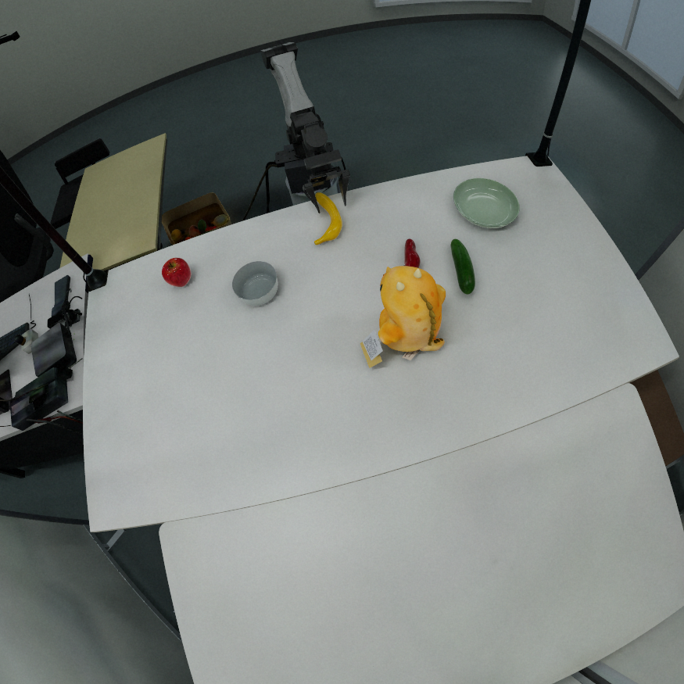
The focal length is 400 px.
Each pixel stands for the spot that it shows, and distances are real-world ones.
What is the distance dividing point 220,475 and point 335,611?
0.39 m

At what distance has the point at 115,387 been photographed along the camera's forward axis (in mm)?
958

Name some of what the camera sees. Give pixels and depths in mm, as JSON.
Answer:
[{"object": "chair", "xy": [77, 161], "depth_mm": 1827}, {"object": "orange toy dinosaur", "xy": [417, 295], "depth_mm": 735}, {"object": "gray bowl", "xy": [259, 280], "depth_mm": 1047}, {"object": "yellow banana", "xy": [327, 205], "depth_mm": 1097}]

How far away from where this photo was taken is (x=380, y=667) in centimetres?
63.3

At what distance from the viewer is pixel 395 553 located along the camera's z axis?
0.74 meters

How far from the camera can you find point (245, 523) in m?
0.79

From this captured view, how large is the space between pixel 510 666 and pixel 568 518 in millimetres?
345

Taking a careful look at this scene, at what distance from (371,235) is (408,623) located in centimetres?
95.0

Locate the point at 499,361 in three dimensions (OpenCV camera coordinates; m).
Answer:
(0.364, 0.044, 0.886)

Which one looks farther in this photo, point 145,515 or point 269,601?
point 145,515

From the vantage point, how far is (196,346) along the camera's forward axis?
0.98 m

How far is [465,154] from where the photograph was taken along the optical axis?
2262mm

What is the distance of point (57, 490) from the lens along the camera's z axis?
159.4cm

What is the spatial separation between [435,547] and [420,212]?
2.844 ft

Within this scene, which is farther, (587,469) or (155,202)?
(155,202)

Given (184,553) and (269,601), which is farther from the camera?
(184,553)

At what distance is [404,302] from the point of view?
29.12 inches

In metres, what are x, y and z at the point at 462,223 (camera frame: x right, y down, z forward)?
(0.340, -0.333, 1.068)
